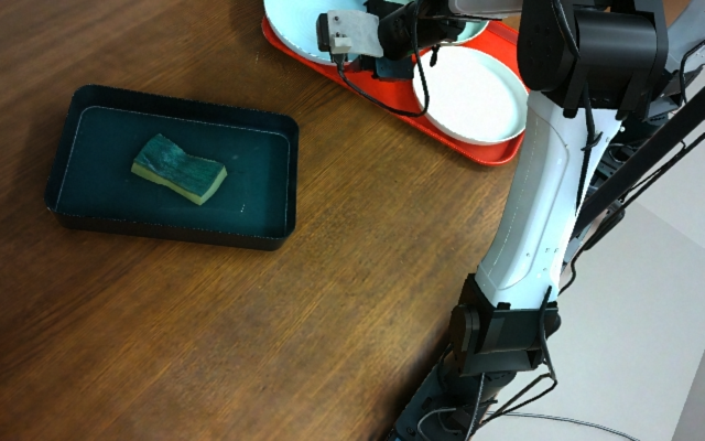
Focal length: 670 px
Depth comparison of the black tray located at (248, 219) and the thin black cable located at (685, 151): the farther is the black tray.
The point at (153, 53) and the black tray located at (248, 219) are 29.1 centimeters apart.
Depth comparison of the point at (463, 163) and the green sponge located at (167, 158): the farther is the point at (463, 163).
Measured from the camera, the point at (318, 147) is 88.0 centimeters away.
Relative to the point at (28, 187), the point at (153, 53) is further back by 15.1 centimeters.
